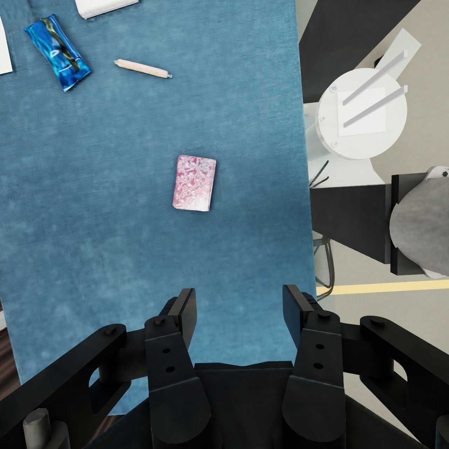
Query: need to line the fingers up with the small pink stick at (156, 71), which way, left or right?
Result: Looks like left.
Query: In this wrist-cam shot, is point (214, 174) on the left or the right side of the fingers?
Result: I'd say left.
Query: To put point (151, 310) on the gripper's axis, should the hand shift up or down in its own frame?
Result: It's down.
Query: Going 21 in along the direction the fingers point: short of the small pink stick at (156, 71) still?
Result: No
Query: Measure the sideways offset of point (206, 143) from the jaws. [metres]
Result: Probably 0.051 m left.
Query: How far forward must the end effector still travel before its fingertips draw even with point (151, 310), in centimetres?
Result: Looks like 29.9 cm.
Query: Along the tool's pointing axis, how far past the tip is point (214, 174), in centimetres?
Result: Roughly 29.5 cm ahead of the tips.
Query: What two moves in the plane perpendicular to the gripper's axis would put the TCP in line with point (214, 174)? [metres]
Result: Move the gripper 0.036 m left and 0.101 m up.
